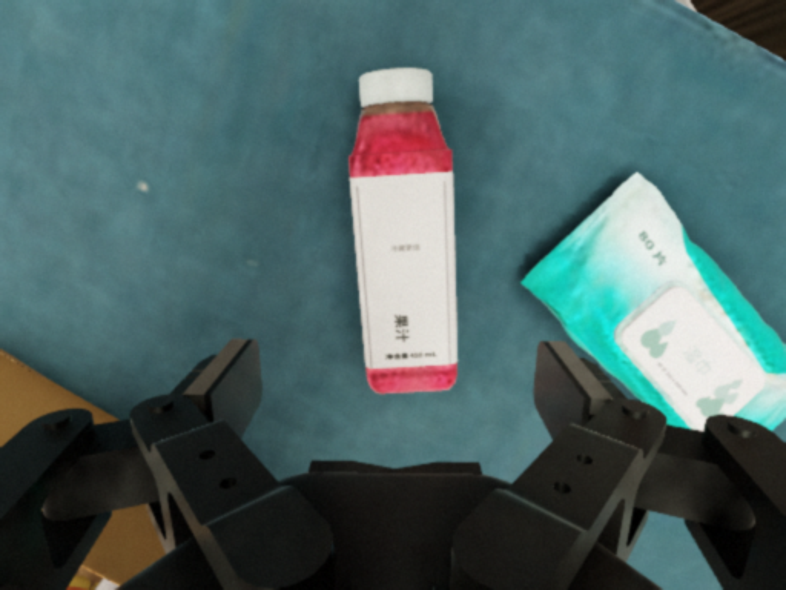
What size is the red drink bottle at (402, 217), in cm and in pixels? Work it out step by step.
True size ≈ 16.1 cm
Edge pixels: (398, 101), (408, 391)
Apparent size = √((408 - 398)² + (391 - 101)²) = 290 px
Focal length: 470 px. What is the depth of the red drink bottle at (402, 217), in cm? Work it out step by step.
Depth = focal length × true size / apparent size = 470 × 16.1 / 290 = 26.1 cm
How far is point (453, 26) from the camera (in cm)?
27.9
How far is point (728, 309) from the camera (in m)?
0.285
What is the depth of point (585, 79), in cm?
28.7
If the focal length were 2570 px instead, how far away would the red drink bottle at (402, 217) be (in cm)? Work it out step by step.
Depth = focal length × true size / apparent size = 2570 × 16.1 / 290 = 142.7 cm
